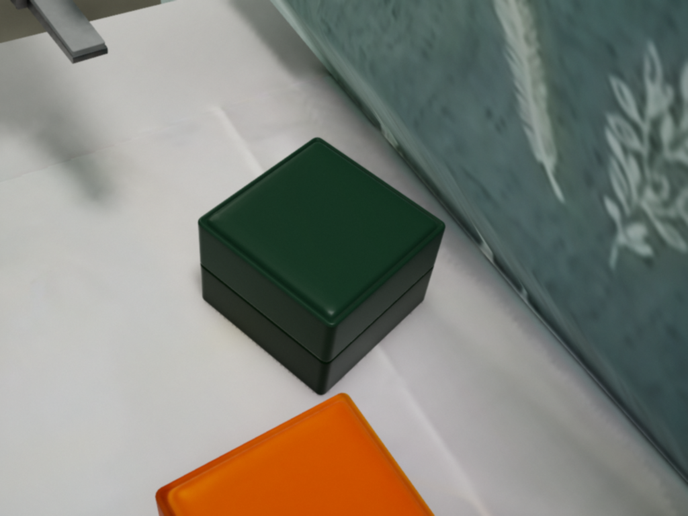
Operator: Which one is closer up, the green watch box at [326, 307] or the point at [228, 503]?
Robot: the point at [228, 503]
Operator: Which one is closer up, the point at [1, 39] or the point at [287, 359]?
Robot: the point at [287, 359]
Operator: i need the depth for the point at [384, 318]
Use cm. Round it.
Robot: 49 centimeters
Operator: Estimate how far from the lens the point at [216, 229] is. Use cm. Round it.
Robot: 46 centimeters
Operator: Determine whether the point at [311, 288] is located at a distance greater than 30 centimeters from the camera.
Robot: yes
